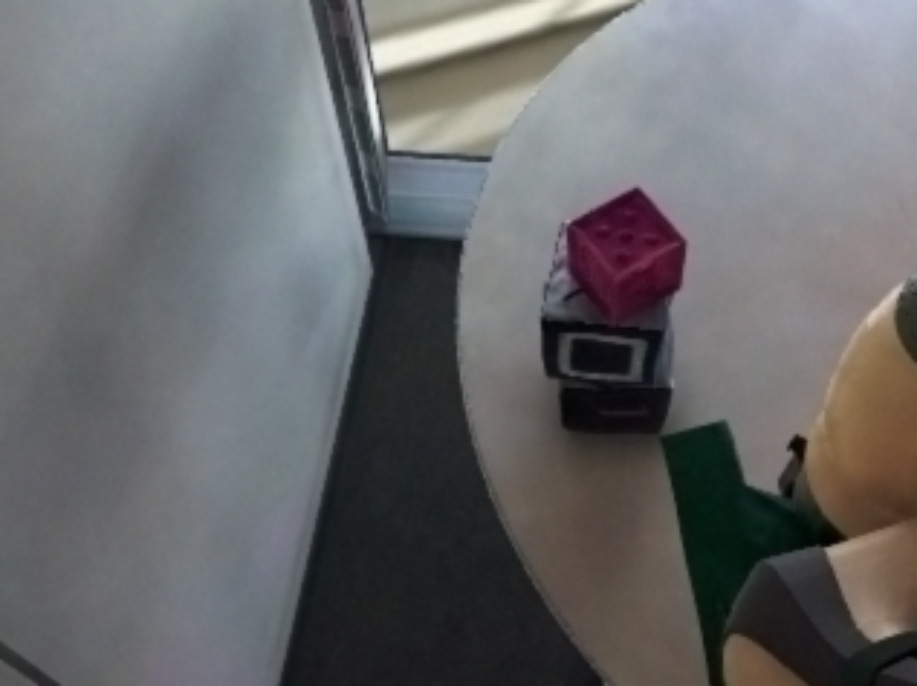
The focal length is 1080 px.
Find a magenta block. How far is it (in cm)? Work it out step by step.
Pixel: (632, 233)
Endpoints: (598, 208), (655, 303)
Apparent size = sqrt((655 - 598)**2 + (303 - 208)**2) = 111 px
Actual size ~ 7.4 cm
Depth = focal length * actual size / apparent size = 1080 * 7.4 / 111 = 72.0 cm
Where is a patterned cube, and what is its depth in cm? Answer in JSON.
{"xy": [582, 328], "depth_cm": 69.8}
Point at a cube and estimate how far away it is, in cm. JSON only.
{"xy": [617, 403], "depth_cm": 76.9}
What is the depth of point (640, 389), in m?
0.753
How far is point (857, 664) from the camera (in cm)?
33.6
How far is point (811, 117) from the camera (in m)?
1.013
